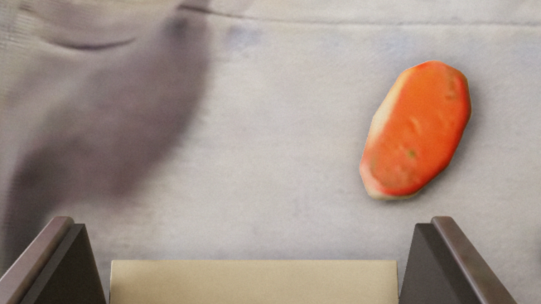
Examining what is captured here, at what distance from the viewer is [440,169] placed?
110mm

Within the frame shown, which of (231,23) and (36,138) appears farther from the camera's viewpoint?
(231,23)

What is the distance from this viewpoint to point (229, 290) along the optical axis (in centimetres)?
8.9

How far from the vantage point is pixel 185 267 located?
90 mm

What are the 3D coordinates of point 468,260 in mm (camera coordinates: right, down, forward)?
(32, 18, 67)

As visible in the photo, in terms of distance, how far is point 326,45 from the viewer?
0.418ft

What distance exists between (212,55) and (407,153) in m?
0.066

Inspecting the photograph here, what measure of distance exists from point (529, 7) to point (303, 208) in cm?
8.7

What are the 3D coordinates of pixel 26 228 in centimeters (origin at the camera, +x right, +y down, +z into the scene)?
(-6.5, 2.0, 10.8)

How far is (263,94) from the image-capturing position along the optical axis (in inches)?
4.94

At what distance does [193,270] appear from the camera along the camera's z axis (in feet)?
0.296

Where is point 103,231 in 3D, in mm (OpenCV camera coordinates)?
(-47, 23, 115)

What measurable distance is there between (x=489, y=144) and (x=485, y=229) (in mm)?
24

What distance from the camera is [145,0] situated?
12.3cm

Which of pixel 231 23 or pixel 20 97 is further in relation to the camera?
pixel 231 23

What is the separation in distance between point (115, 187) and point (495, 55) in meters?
0.116

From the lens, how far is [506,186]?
4.41 inches

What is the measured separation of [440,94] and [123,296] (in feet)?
0.310

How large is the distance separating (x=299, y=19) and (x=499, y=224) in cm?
8.3

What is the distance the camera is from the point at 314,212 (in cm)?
11.6
